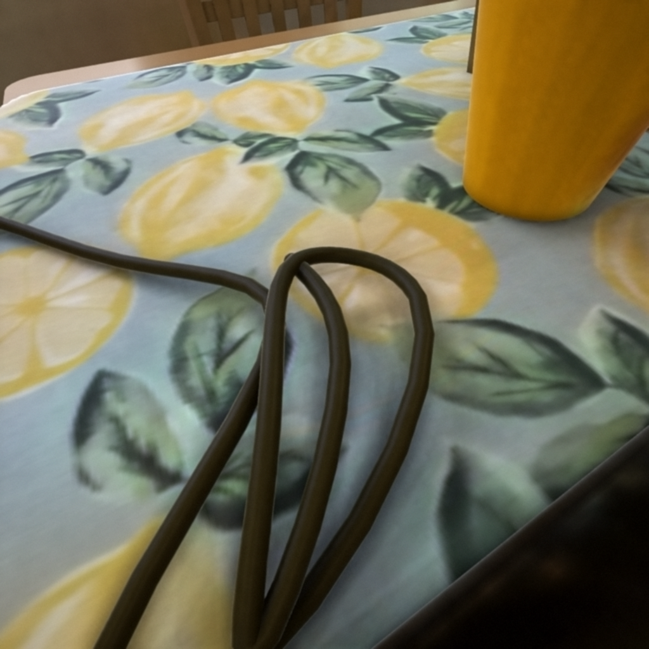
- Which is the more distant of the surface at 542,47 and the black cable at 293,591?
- The surface at 542,47
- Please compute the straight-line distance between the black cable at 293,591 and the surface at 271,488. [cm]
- 1.6 cm
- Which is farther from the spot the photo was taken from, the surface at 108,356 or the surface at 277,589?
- The surface at 108,356
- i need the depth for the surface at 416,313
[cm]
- 10.1 cm
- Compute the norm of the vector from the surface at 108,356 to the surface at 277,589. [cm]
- 8.2 cm
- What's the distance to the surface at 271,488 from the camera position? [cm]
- 7.1 cm
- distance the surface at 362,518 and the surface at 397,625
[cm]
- 1.9 cm
